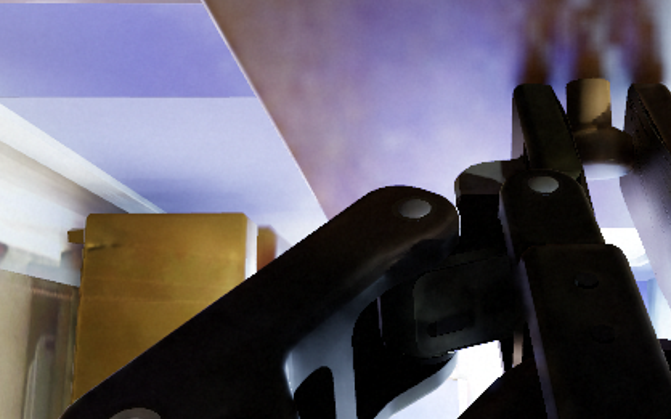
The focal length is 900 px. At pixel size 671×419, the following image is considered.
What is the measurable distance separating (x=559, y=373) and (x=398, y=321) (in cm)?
4.2

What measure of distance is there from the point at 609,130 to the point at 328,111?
57 mm

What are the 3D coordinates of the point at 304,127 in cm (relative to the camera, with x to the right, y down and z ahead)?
(-0.7, -1.8, 19.4)

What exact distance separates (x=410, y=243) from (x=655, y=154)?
0.052 m

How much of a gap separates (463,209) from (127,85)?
6.070 ft

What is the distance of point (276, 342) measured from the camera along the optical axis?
96 millimetres

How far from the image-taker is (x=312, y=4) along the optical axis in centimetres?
12.7

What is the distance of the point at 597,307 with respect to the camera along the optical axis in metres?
0.090

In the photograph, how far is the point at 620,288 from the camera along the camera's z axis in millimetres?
93

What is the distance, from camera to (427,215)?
118mm

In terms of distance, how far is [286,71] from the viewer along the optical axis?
0.514ft

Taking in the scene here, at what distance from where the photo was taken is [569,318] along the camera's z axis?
0.089 meters

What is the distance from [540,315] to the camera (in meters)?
0.091

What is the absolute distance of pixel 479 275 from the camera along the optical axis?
0.119 m

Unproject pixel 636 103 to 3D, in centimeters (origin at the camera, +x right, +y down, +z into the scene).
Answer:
(5.3, -1.9, 15.3)

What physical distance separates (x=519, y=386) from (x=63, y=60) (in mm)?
1770

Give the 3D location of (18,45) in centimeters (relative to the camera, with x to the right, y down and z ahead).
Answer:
(-56.5, -29.6, 168.1)

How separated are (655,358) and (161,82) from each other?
1.856 metres
